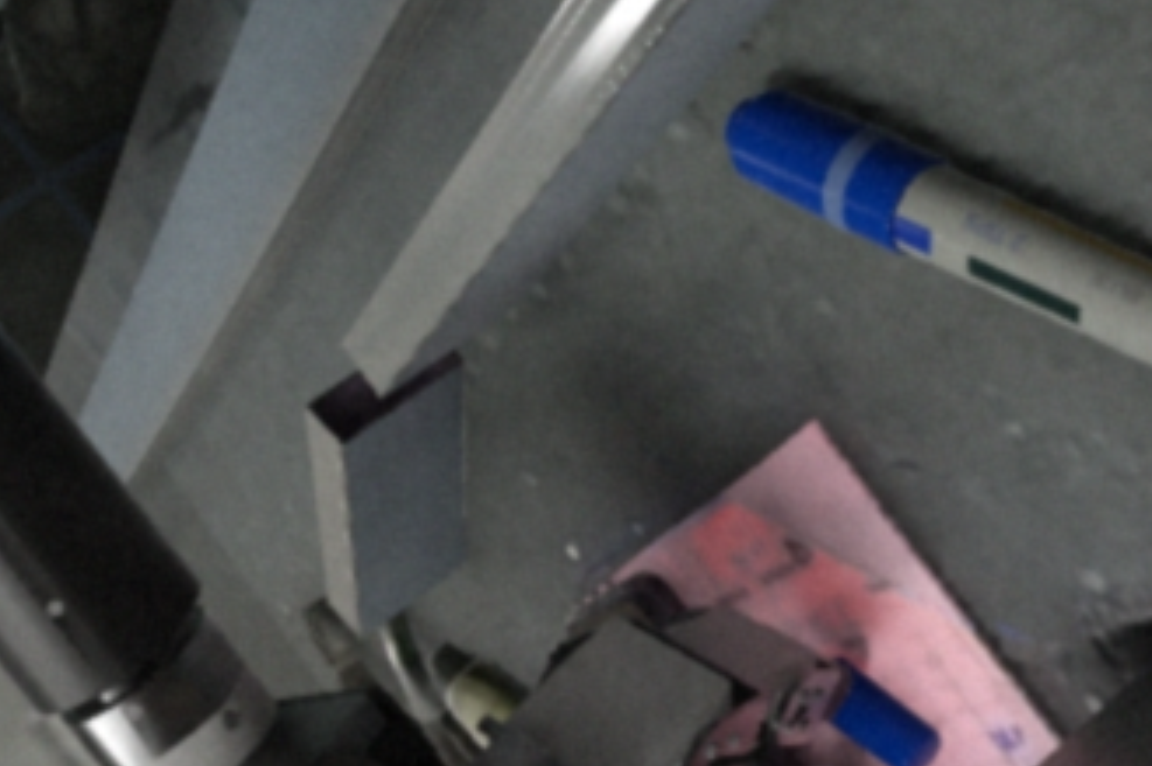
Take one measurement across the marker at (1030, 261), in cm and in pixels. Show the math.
True size ≈ 1.7 cm
Edges: (1012, 300), (1053, 216)
Apparent size = √((1053 - 1012)² + (300 - 216)²) = 93 px
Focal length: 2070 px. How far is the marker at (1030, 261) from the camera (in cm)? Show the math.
Depth = focal length · true size / apparent size = 2070 · 1.7 / 93 = 37.8 cm
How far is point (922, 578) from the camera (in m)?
0.48
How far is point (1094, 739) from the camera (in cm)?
41.9
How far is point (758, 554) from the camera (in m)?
0.55
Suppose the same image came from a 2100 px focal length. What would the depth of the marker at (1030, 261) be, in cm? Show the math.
Depth = focal length · true size / apparent size = 2100 · 1.7 / 93 = 38.4 cm
